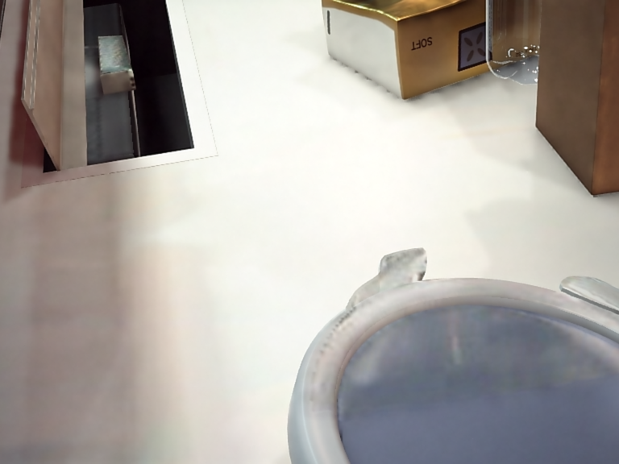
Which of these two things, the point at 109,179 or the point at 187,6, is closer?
the point at 109,179

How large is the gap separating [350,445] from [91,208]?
1.222 feet

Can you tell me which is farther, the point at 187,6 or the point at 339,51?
the point at 187,6

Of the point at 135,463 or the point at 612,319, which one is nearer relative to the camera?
the point at 612,319

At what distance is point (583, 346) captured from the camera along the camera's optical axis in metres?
0.399

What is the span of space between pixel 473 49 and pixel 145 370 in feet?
1.143

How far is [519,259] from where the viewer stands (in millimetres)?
587

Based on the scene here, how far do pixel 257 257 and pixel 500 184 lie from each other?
151mm

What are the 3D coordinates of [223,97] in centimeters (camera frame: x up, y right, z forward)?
(9.3, -5.9, 78.3)

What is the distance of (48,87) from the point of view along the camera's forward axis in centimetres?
77.0

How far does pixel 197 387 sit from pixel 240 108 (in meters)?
0.288

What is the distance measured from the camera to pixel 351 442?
1.104 feet

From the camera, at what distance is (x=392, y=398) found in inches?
14.05

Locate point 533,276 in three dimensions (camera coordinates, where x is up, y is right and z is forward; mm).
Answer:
(-23, 114, 573)

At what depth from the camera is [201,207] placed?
660 mm

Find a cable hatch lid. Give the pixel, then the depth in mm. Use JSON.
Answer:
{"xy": [64, 75], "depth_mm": 840}

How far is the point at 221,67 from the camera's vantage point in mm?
825

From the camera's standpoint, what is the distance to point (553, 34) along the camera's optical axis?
64.8 cm
